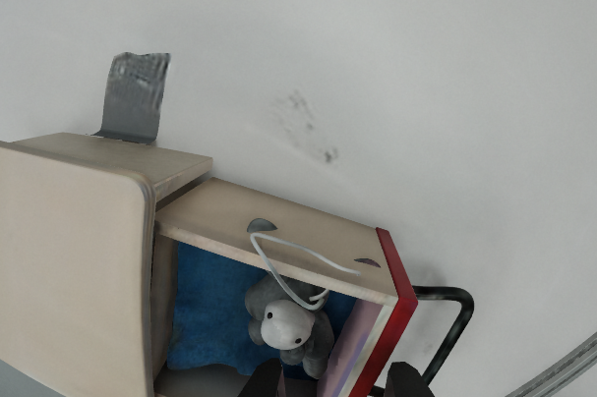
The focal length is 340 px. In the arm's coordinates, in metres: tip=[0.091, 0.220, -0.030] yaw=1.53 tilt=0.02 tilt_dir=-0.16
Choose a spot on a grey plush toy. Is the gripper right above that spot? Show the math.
Grey plush toy: at (268, 299)
Where the gripper would land: (334, 309)
Gap right in the image ≈ -0.032 m
Gap up in the image ≈ 0.019 m
Image right, in the arm's axes = (cos(yaw), sin(yaw)) = (cos(1.53), sin(1.53)) = (0.041, 0.999)
Image up, in the arm's axes = (-sin(yaw), cos(yaw)) = (-0.999, 0.041)
Move = gap right × image right + gap up × image up = -0.032 × (0.041, 0.999) + 0.019 × (-0.999, 0.041) = (-0.020, -0.031) m
Goal = tip + move = (0.091, 0.220) + (-0.020, -0.031) = (0.071, 0.189) m
Length of the move = √((-0.020)² + (-0.031)²) = 0.037 m
Lined up (within 0.02 m)? 0.037 ≥ 0.02, so no
